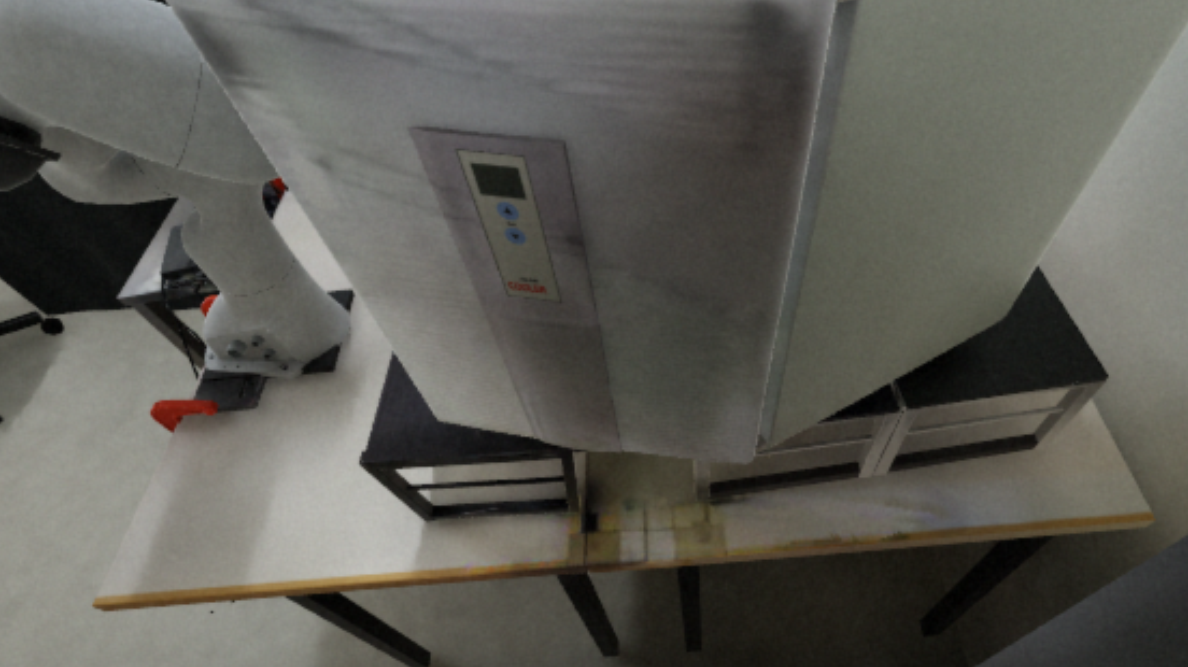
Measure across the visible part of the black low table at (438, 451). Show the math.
True size ≈ 24.9 cm
Edges: (374, 418), (557, 512)
Apparent size = sqrt((557 - 374)^2 + (512 - 418)^2) = 206 px
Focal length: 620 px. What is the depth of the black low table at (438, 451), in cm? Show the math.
Depth = focal length * true size / apparent size = 620 * 24.9 / 206 = 74.9 cm
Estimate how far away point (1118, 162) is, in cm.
82.6
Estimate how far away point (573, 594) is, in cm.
105.9
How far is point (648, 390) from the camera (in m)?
0.54
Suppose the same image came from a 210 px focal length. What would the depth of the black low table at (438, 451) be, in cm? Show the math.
Depth = focal length * true size / apparent size = 210 * 24.9 / 206 = 25.4 cm
